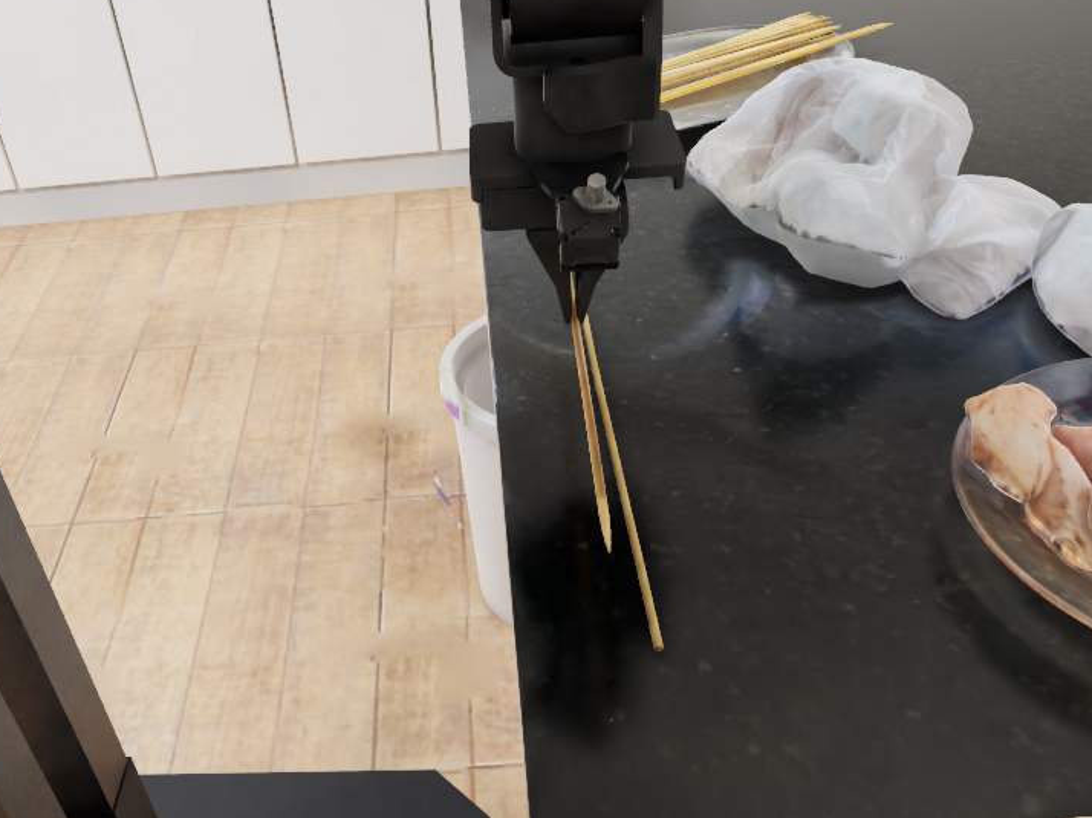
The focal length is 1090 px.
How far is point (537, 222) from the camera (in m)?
0.53
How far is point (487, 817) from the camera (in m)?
1.18
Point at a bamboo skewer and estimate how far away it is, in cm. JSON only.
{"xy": [591, 430], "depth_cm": 51.6}
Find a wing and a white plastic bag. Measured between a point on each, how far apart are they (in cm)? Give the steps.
Wing: pixel (1001, 433), depth ≈ 53.0 cm
White plastic bag: pixel (828, 184), depth ≈ 62.9 cm
Gap across the image ≈ 15.4 cm
Depth gap = 62.9 - 53.0 = 9.9 cm
Distance = √(gap across the image² + depth gap²) = √(15.4² + 9.9²) = 18.3 cm
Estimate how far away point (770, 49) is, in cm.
100.4
